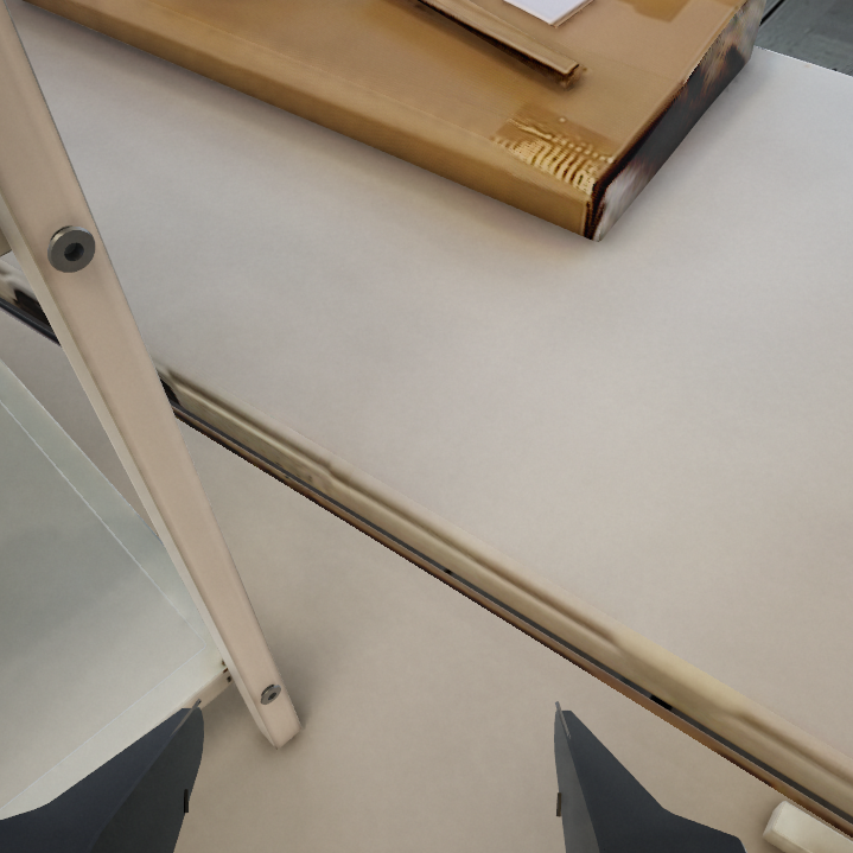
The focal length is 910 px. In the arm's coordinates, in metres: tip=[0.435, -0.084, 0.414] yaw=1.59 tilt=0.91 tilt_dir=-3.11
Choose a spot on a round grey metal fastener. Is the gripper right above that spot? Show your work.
Round grey metal fastener: at (65, 242)
Where the gripper would land: below the picture
Error right in the picture: about -0.074 m
Error up in the picture: about 0.113 m
Picture right, in the arm's axes = (cos(yaw), sin(yaw)) = (cos(1.59), sin(1.59)) = (-0.019, 1.000)
Picture up, in the arm's axes = (-sin(yaw), cos(yaw)) = (-1.000, -0.019)
Move = error right * picture right + error up * picture up = -0.074 * (-0.019, 1.000) + 0.113 * (-1.000, -0.019) = (-0.112, -0.076) m
Target = tip + move = (0.435, -0.084) + (-0.112, -0.076) = (0.323, -0.160) m
Distance to move = sqrt((-0.112)^2 + (-0.076)^2) = 0.135 m
Lined up (within 0.02 m)? 0.135 >= 0.02, so no
